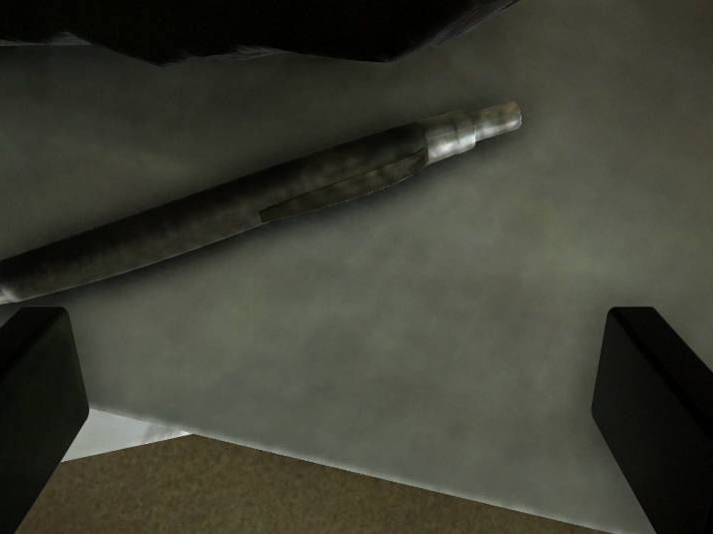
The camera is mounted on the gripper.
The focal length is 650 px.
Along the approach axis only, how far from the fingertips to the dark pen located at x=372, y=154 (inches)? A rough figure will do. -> 1 in
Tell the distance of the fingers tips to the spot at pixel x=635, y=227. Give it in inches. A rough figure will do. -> 3 in
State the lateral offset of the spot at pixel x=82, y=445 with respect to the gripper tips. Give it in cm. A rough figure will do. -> Left: 10 cm
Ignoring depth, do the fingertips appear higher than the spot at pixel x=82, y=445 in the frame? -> Yes
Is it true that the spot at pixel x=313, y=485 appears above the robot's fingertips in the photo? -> No
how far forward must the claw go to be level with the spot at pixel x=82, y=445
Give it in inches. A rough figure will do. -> 3 in
